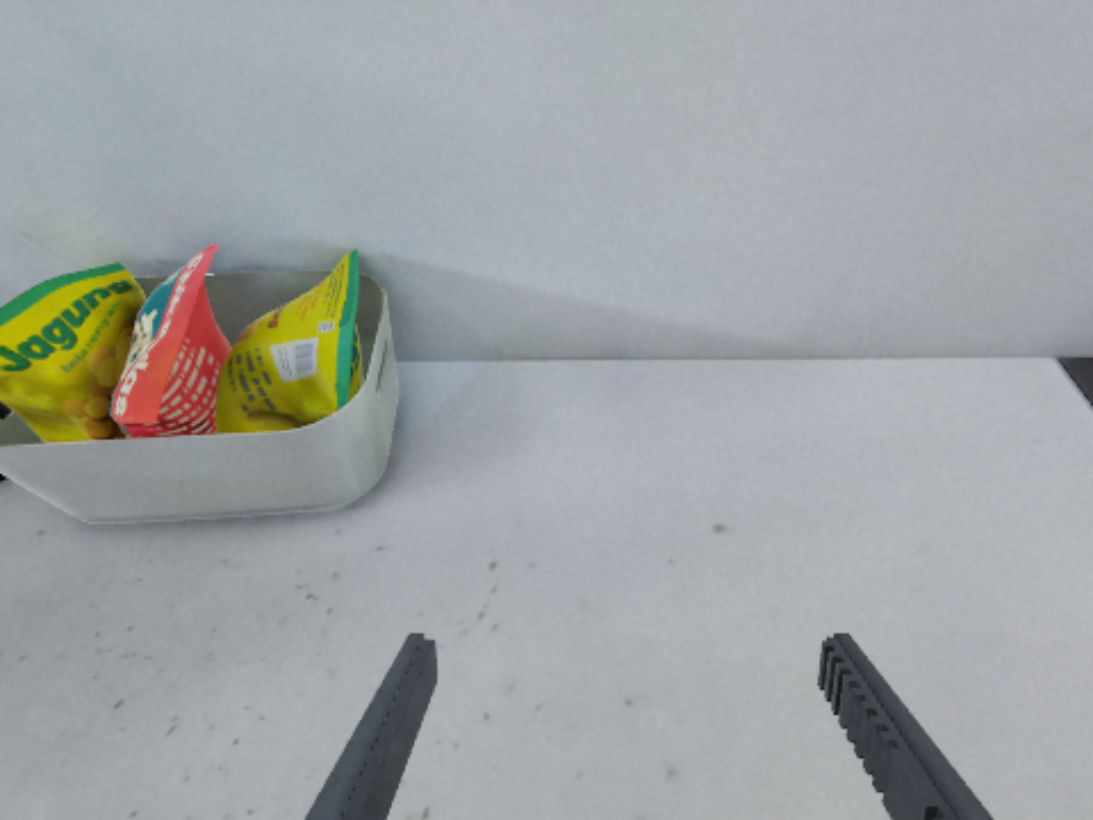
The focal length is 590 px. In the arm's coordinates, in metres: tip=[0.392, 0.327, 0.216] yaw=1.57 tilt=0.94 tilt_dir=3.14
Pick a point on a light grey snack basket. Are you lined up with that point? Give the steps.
Light grey snack basket: pixel (317, 477)
Going straight down, the gripper lands at: (605, 795)
Offset right in the image ≈ -0.187 m
Offset up in the image ≈ 0.171 m
Image right, in the arm's axes = (cos(yaw), sin(yaw)) = (cos(1.57), sin(1.57)) = (0.001, 1.000)
Image up, in the arm's axes = (-sin(yaw), cos(yaw)) = (-1.000, 0.001)
Move = offset right * image right + offset up * image up = -0.187 * (0.001, 1.000) + 0.171 * (-1.000, 0.001) = (-0.171, -0.187) m
Target = tip + move = (0.392, 0.327) + (-0.171, -0.187) = (0.221, 0.140) m
Distance to move = sqrt((-0.171)^2 + (-0.187)^2) = 0.253 m
Lined up (within 0.02 m)? 0.253 >= 0.02, so no
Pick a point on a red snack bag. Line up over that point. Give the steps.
Red snack bag: pixel (160, 365)
Going straight down, the gripper lands at: (605, 795)
Offset right in the image ≈ -0.261 m
Offset up in the image ≈ 0.198 m
Image right, in the arm's axes = (cos(yaw), sin(yaw)) = (cos(1.57), sin(1.57)) = (0.001, 1.000)
Image up, in the arm's axes = (-sin(yaw), cos(yaw)) = (-1.000, 0.001)
Move = offset right * image right + offset up * image up = -0.261 * (0.001, 1.000) + 0.198 * (-1.000, 0.001) = (-0.198, -0.261) m
Target = tip + move = (0.392, 0.327) + (-0.198, -0.261) = (0.194, 0.066) m
Distance to move = sqrt((-0.198)^2 + (-0.261)^2) = 0.328 m
Lined up already (within 0.02 m)? 0.328 >= 0.02, so no
